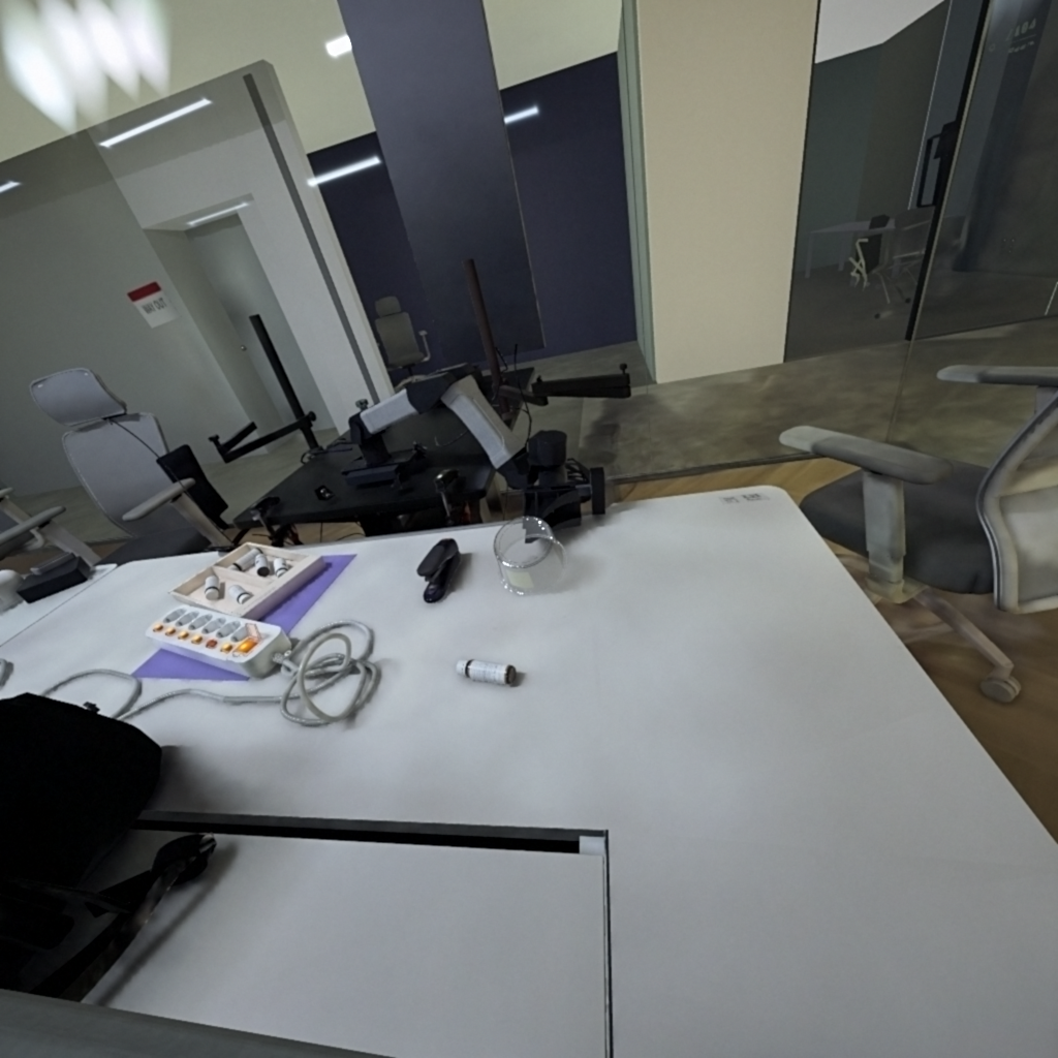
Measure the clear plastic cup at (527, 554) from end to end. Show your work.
True size ≈ 12.7 cm
Edges: (510, 520), (546, 591)
Apparent size = sqrt((546 - 510)^2 + (591 - 520)^2) = 80 px
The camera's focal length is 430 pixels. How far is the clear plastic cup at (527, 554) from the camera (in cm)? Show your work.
Distance = focal length * true size / apparent size = 430 * 12.7 / 80 = 68.3 cm
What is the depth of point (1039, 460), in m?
0.78
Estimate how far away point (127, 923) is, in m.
0.38
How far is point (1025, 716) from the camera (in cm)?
104.6
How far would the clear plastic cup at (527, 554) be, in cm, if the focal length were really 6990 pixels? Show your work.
Distance = focal length * true size / apparent size = 6990 * 12.7 / 80 = 1109.7 cm
